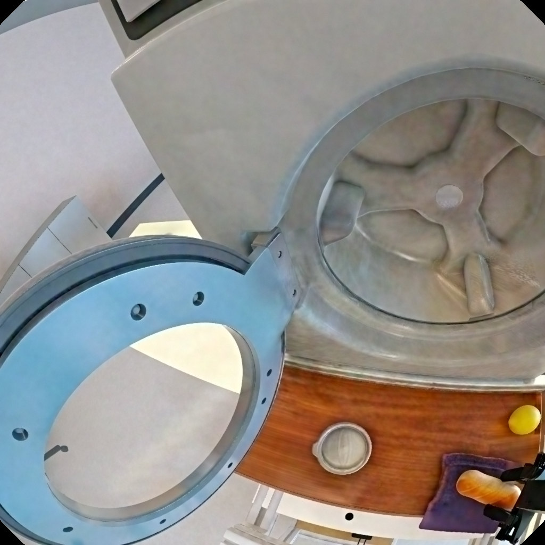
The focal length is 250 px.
Q: Distance to the round container at (340,441) exceeds distance to point (132,299) by how much? Answer in millimeters. Just the number.
A: 166
Q: From where this photo was taken, how far away is the yellow lemon at (518,420)? Answer in millimeters. Just the number.
A: 169
Q: What's the distance to point (433,362) from the camera position? Answer in millimeters. Just the number.
A: 226
Q: Say the depth of point (303,421). Answer in millimeters. Just the number.
A: 302
Q: What depth would a depth sensor at the camera report for point (99,280)? Answer in millimeters. Just the number.
A: 74
